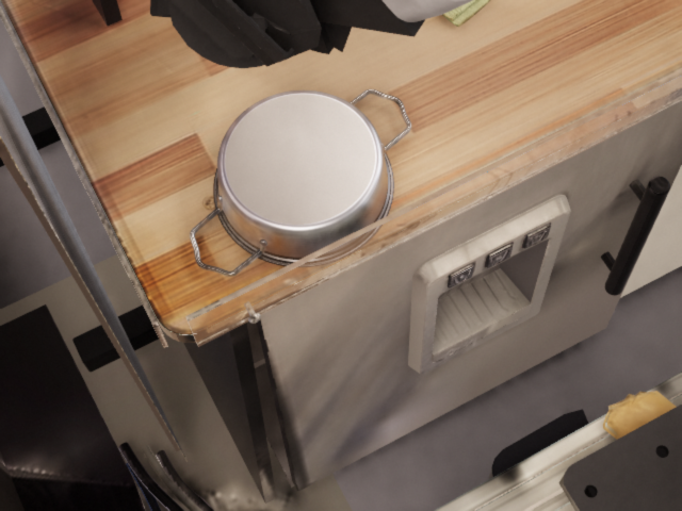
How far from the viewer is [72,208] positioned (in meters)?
1.222

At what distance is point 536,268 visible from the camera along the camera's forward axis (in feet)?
2.748

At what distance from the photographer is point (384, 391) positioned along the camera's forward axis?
3.040 ft

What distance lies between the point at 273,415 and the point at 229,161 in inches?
20.72

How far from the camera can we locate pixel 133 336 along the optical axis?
112.6 centimetres

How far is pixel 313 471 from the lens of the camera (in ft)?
3.352

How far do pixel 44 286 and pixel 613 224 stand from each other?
1.983 feet

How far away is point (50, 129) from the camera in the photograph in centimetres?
123.4

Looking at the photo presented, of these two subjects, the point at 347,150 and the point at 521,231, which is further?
the point at 521,231

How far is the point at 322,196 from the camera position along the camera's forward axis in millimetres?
592

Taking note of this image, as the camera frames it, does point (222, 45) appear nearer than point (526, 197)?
Yes

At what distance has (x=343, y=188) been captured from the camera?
0.594 m

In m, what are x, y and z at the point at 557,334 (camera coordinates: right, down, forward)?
(0.196, 0.072, 1.045)

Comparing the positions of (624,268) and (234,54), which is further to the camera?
(624,268)

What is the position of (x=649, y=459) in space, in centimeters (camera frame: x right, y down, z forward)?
(14.6, 9.6, 54.5)

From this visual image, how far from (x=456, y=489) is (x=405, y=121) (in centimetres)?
53.6

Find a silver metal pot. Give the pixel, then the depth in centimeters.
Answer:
(286,197), 59.3 centimeters

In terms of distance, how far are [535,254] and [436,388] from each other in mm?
212
